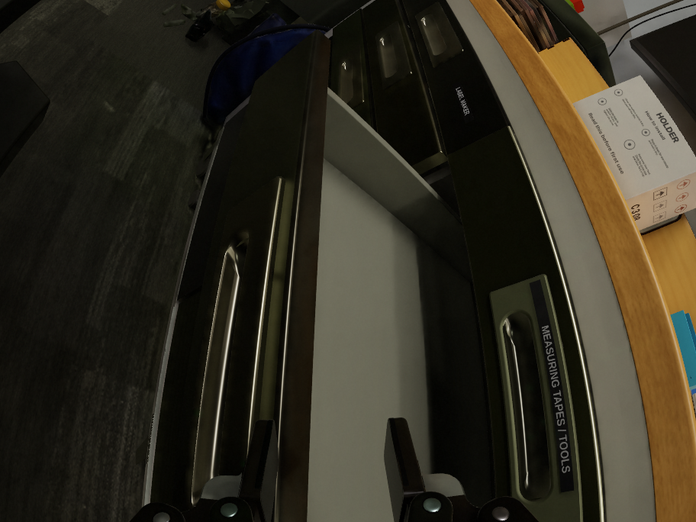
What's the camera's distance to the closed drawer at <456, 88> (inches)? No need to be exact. 19 inches
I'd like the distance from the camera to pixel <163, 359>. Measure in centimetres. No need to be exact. 71 centimetres
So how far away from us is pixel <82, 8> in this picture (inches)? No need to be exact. 38 inches
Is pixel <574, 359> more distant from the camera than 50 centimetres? no
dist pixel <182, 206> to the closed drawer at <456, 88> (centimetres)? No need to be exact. 88 centimetres
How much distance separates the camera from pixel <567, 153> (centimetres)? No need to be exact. 34 centimetres
